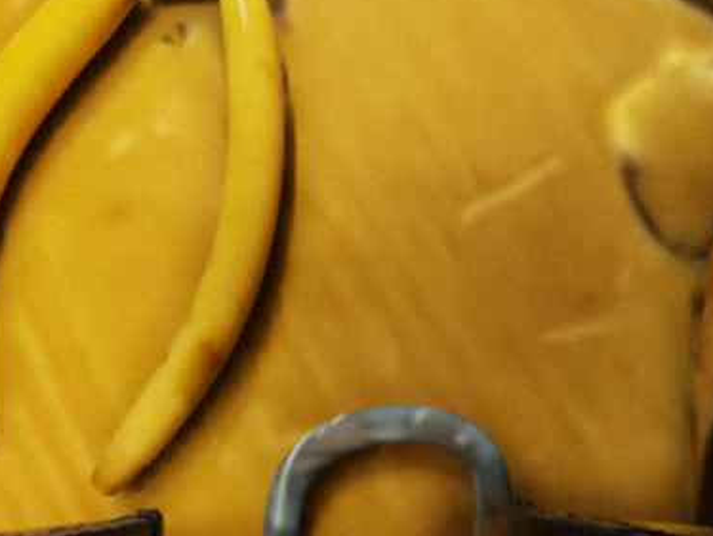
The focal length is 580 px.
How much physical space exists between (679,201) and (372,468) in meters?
0.059

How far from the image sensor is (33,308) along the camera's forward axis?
88 millimetres

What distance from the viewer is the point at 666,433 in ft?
0.273

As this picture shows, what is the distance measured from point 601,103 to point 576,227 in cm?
1.9

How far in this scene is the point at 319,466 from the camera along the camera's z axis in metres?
0.079

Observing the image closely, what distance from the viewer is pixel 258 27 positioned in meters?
0.080

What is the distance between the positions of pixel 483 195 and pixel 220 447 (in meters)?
0.054

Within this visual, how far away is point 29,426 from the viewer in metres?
0.087

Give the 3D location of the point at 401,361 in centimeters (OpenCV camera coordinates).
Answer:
(0.7, 1.4, 8.5)

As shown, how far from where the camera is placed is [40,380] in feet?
0.287

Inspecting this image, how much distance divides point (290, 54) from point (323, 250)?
30mm

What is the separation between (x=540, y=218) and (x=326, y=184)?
32 mm

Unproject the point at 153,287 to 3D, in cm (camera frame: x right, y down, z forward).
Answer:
(-3.0, 0.3, 8.7)

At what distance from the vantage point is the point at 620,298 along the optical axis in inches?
3.32

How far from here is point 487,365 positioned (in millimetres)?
85

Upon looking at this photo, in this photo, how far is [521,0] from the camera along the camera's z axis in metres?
0.087

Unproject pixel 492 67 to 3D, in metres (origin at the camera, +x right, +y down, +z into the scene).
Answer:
(0.020, -0.030, 0.087)
